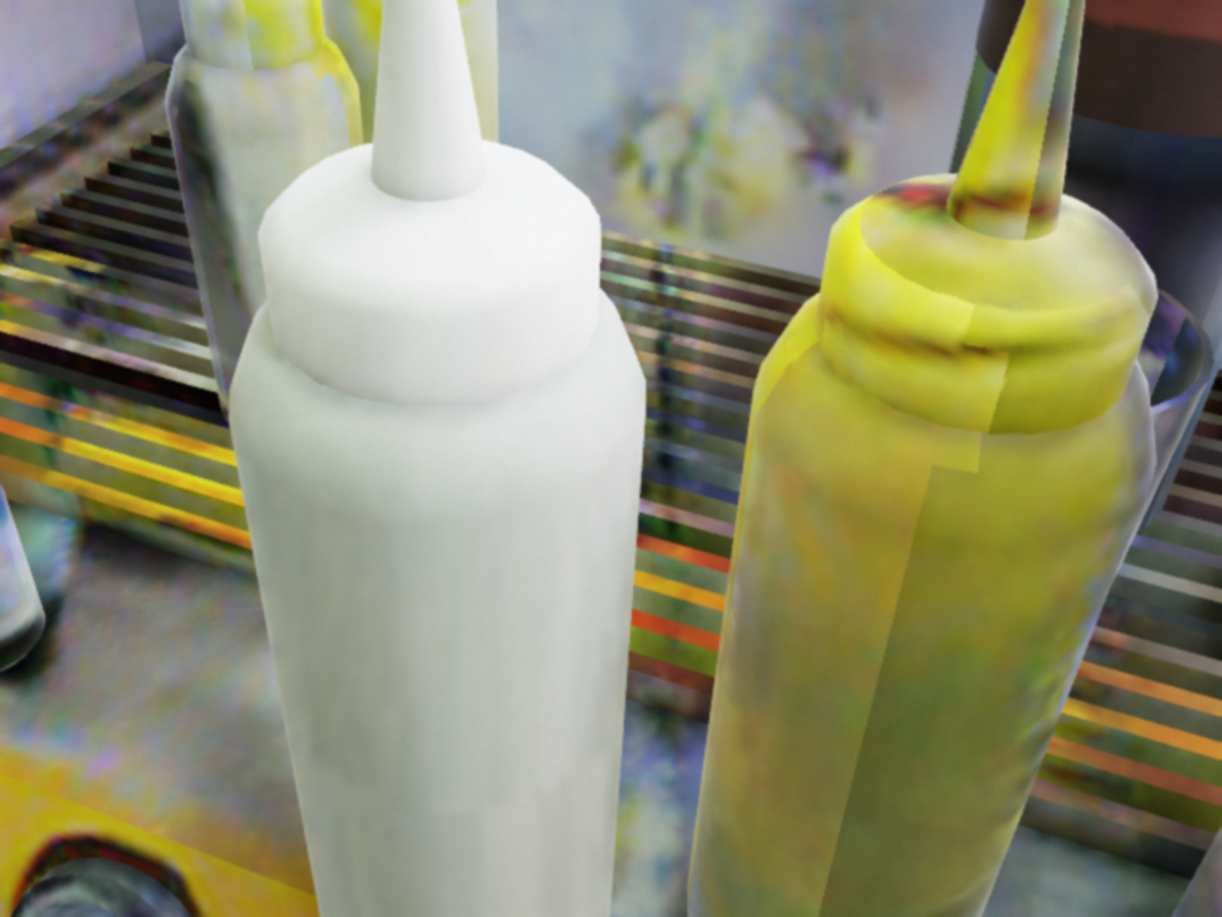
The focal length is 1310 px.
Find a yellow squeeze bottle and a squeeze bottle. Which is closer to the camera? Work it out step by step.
Yellow squeeze bottle: pixel (888, 694), depth: about 21.0 cm
Squeeze bottle: pixel (436, 483), depth: about 17.7 cm
Compare the depths: 17.7 < 21.0
Closer: squeeze bottle
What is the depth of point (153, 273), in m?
0.500
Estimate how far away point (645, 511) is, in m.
0.397
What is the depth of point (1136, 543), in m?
0.395
